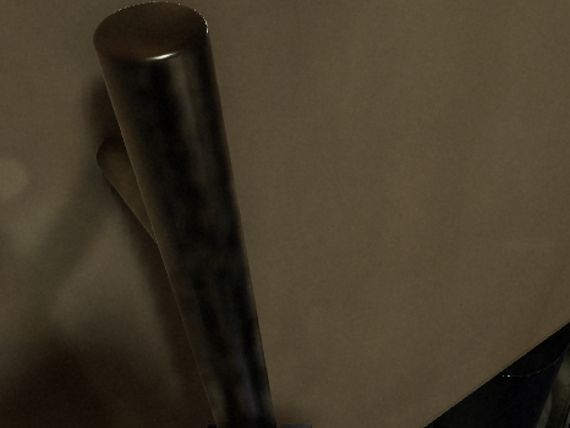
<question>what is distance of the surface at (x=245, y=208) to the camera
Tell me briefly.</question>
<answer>14.0 cm, roughly.</answer>
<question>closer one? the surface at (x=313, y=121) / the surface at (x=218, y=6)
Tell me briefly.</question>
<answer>The surface at (x=218, y=6) is closest.</answer>
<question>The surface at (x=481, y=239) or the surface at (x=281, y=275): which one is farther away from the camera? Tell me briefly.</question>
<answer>Looks like the surface at (x=481, y=239).</answer>
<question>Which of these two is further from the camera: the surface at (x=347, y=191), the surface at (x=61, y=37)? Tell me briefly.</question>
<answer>My answer is the surface at (x=347, y=191).</answer>
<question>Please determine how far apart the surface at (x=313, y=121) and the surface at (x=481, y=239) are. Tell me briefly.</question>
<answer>My estimate is 10.3 cm.</answer>
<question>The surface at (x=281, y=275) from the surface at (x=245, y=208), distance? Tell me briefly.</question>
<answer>Around 2.9 cm.</answer>
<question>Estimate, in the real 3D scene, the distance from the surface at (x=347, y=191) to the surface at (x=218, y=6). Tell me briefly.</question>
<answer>About 6.2 cm.</answer>
